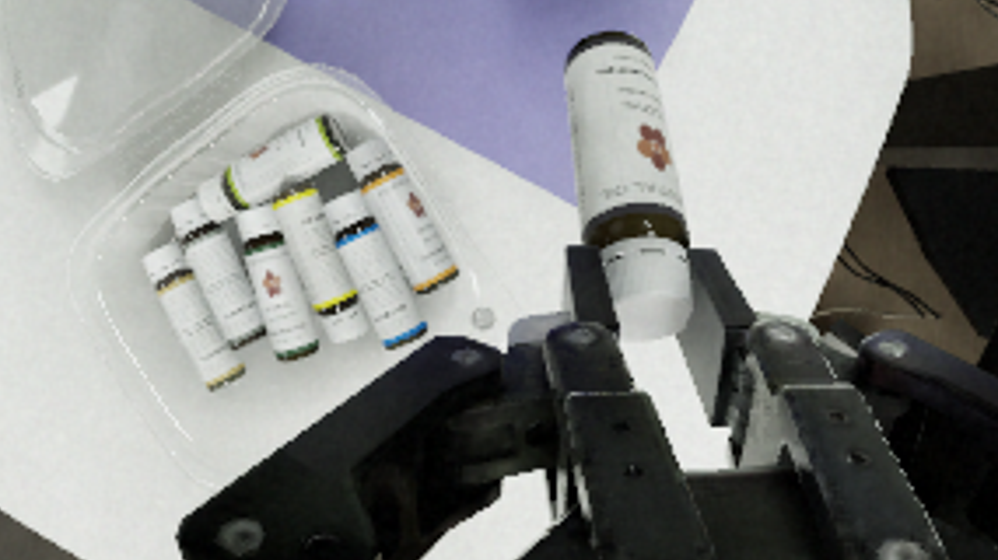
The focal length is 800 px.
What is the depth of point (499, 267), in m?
0.398
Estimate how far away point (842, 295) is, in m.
1.141
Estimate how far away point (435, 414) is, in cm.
10.7
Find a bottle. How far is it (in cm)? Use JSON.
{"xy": [646, 218], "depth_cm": 16.3}
